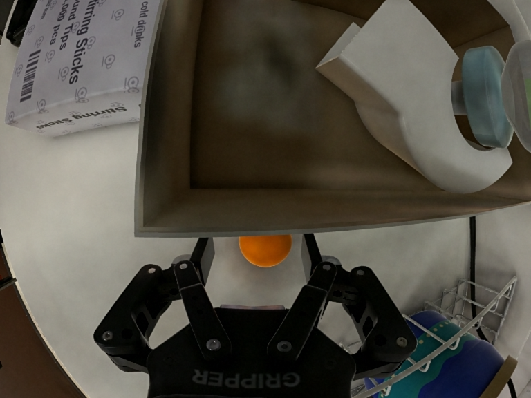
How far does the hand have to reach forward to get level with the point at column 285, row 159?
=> 0.039m more.
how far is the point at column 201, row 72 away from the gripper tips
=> The gap is 0.143m.
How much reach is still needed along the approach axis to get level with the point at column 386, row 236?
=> About 0.038m along the axis.
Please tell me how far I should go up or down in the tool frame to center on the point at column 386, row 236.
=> Move the gripper 0.028m down.
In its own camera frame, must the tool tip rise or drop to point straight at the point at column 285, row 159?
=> Camera frame says up.
